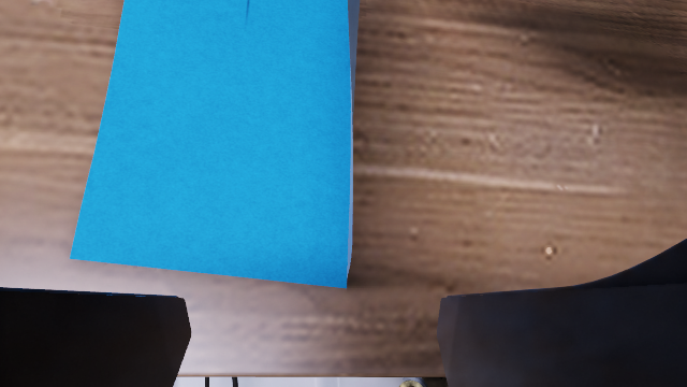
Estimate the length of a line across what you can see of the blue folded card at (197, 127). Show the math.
Actual span ~ 13.6 cm
Edge pixels: (102, 117), (353, 144)
Span in the image = sqrt((353 - 102)**2 + (144 - 117)**2) = 252 px
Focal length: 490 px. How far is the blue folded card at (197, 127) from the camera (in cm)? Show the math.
Depth = focal length * actual span / span in the image = 490 * 13.6 / 252 = 26.4 cm
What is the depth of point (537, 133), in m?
0.310
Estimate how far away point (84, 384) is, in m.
0.072
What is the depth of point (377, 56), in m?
0.307
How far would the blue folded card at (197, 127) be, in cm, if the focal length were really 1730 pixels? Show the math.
Depth = focal length * actual span / span in the image = 1730 * 13.6 / 252 = 93.4 cm
